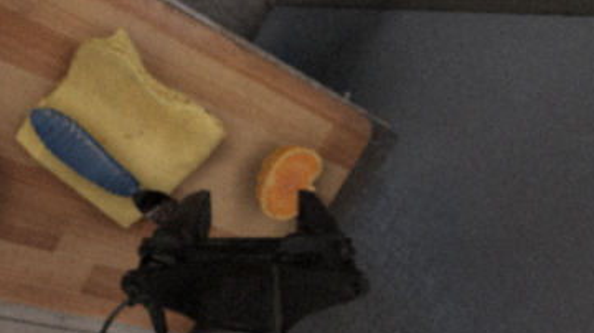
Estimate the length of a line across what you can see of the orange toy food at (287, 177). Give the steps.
True size: about 6.1 cm
Opposite edges: (273, 218), (299, 145)
Apparent size = sqrt((299 - 273)^2 + (218 - 145)^2) = 77 px
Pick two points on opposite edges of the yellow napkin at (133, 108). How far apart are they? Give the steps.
True size: about 10.7 cm
Opposite edges: (71, 62), (202, 160)
Apparent size = sqrt((202 - 71)^2 + (160 - 62)^2) = 164 px
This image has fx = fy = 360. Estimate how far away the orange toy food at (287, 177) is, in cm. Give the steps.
Depth = focal length * true size / apparent size = 360 * 6.1 / 77 = 28.5 cm
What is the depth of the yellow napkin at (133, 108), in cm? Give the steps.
Depth = focal length * true size / apparent size = 360 * 10.7 / 164 = 23.5 cm
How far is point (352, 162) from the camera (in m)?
0.322
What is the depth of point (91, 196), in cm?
25.3
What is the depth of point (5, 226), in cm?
25.0
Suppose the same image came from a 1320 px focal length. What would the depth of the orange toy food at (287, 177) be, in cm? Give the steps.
Depth = focal length * true size / apparent size = 1320 * 6.1 / 77 = 104.6 cm
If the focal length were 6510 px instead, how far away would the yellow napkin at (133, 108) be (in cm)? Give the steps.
Depth = focal length * true size / apparent size = 6510 * 10.7 / 164 = 424.7 cm
